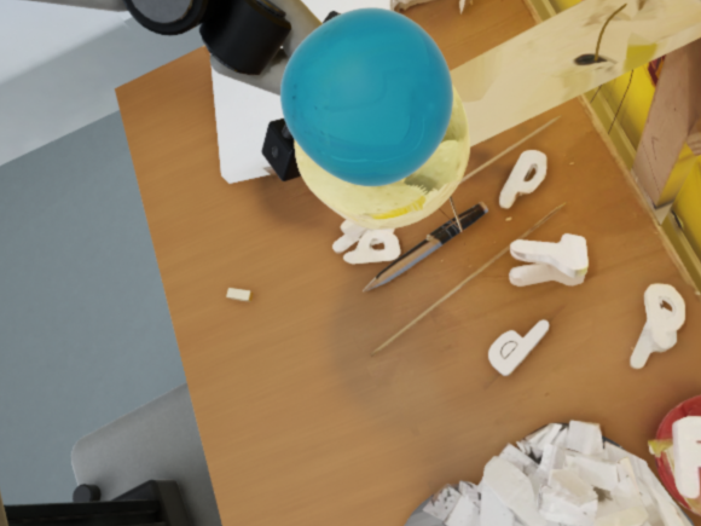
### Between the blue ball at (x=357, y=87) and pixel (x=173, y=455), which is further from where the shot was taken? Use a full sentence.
Of pixel (x=173, y=455) and the blue ball at (x=357, y=87), the one with the larger depth is pixel (x=173, y=455).

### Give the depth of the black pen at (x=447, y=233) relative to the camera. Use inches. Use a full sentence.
The black pen at (x=447, y=233) has a depth from the camera of 26.5 inches.

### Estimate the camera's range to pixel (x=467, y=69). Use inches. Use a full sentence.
From the lens, pixel (x=467, y=69) is about 15.9 inches away.

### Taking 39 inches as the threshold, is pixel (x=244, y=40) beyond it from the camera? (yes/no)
no

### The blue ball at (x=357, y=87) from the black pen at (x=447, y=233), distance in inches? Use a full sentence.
From the blue ball at (x=357, y=87) to the black pen at (x=447, y=233) it is 15.2 inches.

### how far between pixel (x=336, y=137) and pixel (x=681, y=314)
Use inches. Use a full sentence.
Measured point to point, pixel (x=336, y=137) and pixel (x=681, y=314) are 16.5 inches apart.

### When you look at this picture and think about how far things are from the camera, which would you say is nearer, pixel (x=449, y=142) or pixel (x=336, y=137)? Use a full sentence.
Of the two, pixel (x=449, y=142) and pixel (x=336, y=137), the one nearest the camera is pixel (x=336, y=137).

